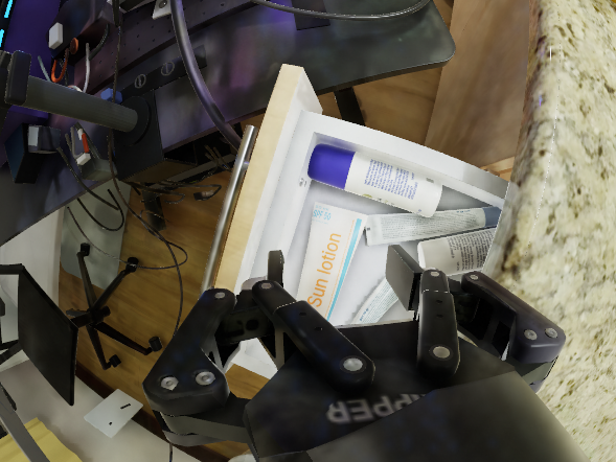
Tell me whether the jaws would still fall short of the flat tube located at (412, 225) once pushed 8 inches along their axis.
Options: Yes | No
No

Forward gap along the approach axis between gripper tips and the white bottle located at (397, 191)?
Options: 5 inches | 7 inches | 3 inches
3 inches

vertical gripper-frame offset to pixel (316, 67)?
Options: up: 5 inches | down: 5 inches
up: 5 inches

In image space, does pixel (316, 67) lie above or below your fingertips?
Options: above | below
above

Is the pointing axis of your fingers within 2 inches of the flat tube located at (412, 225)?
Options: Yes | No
No

